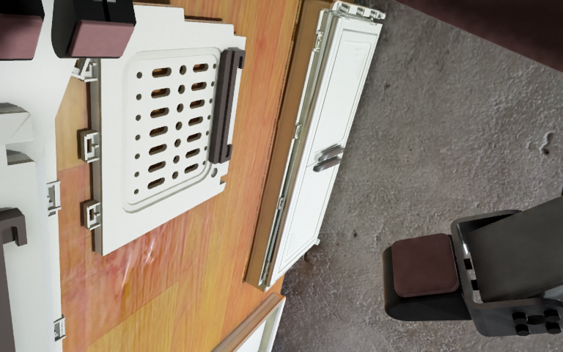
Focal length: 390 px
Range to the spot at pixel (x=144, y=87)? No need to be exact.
33 centimetres.
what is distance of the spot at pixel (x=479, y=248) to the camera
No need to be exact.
13 centimetres.
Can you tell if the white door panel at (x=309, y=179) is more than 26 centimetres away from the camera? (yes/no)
Yes.
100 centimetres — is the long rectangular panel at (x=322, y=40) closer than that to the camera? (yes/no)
Yes.
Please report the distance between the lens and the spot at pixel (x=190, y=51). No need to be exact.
36 centimetres.
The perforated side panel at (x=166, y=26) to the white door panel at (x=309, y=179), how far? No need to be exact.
38 centimetres.
